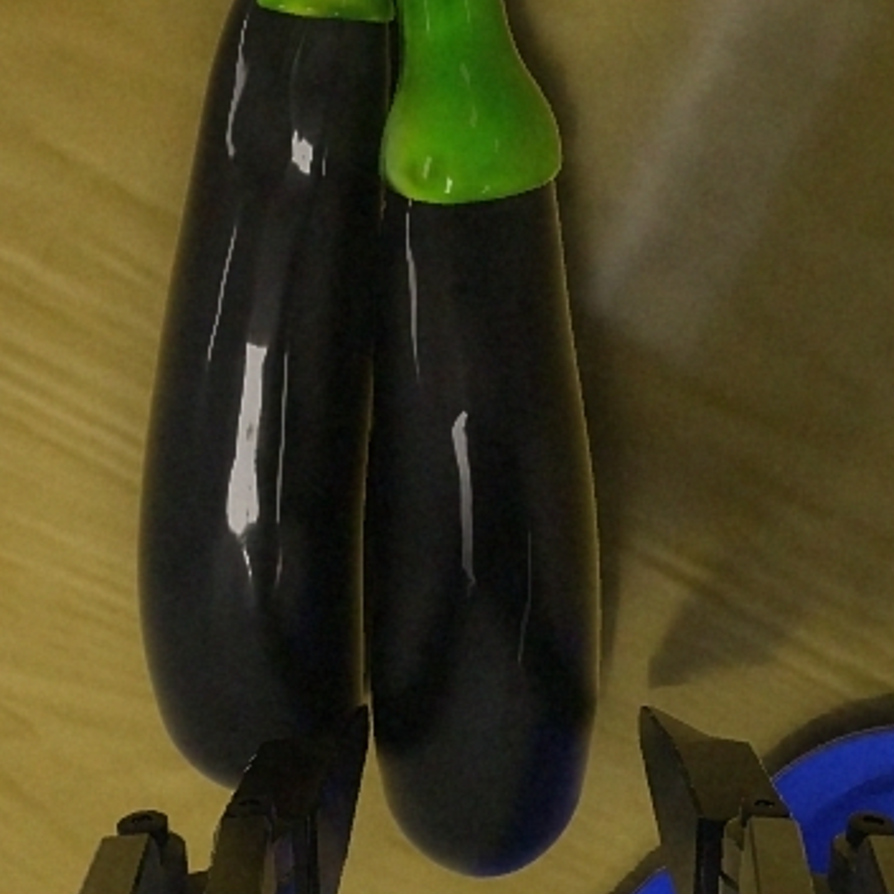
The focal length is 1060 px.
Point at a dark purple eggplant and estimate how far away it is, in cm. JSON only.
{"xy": [466, 229], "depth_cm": 15.1}
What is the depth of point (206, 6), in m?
0.169
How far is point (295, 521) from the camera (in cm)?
17.3
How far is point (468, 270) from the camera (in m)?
0.152
